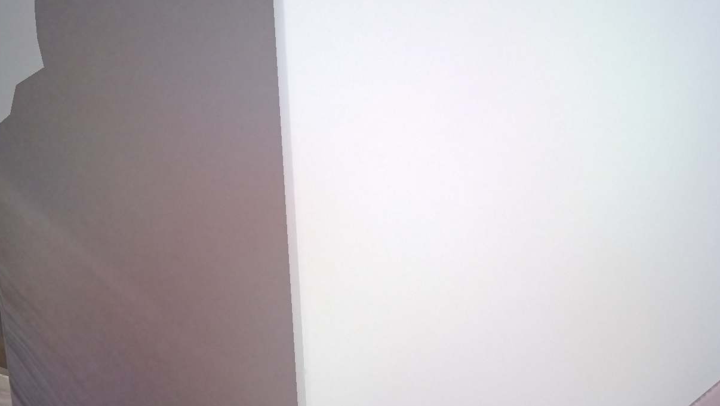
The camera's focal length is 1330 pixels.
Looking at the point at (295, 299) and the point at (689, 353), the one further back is the point at (689, 353).
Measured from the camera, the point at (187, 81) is 41.7 cm away.
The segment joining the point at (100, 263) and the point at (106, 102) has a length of 5.9 cm.
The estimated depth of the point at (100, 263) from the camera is 46.4 cm.
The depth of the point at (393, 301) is 45.0 cm.
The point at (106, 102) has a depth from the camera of 44.2 cm.
